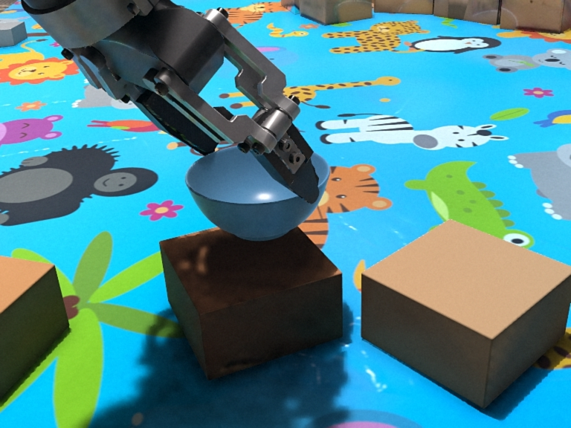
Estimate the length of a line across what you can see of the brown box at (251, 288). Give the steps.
True size ≈ 9.9 cm
Edges: (174, 314), (332, 262)
Size in pixels = √((332 − 174)² + (314 − 262)²) = 166 px
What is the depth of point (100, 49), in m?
0.307
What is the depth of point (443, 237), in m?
0.403
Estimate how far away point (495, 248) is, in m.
0.390
